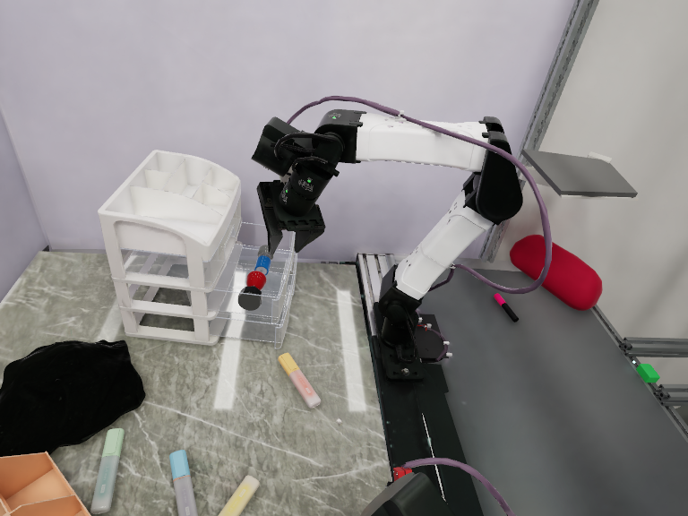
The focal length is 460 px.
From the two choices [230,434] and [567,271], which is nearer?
[230,434]

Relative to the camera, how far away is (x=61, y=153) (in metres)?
0.918

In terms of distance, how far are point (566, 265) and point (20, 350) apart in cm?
111.9

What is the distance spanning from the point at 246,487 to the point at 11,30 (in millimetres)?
839

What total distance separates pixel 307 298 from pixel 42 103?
62.8 centimetres

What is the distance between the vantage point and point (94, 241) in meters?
1.061

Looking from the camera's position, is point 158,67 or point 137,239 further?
point 158,67

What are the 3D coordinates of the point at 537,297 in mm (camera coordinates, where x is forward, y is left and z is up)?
(1077, -458, -94)

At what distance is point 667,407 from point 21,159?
135.6cm

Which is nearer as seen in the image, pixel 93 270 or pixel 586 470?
pixel 586 470

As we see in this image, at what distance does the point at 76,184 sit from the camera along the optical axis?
3.165 feet

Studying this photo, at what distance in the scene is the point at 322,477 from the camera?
675 millimetres

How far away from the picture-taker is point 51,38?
78.8 centimetres

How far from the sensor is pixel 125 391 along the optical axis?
0.727 m

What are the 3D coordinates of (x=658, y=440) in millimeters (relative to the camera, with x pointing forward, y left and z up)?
(798, -551, -319)

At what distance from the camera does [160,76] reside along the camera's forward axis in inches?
33.30

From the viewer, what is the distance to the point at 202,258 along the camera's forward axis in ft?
2.382
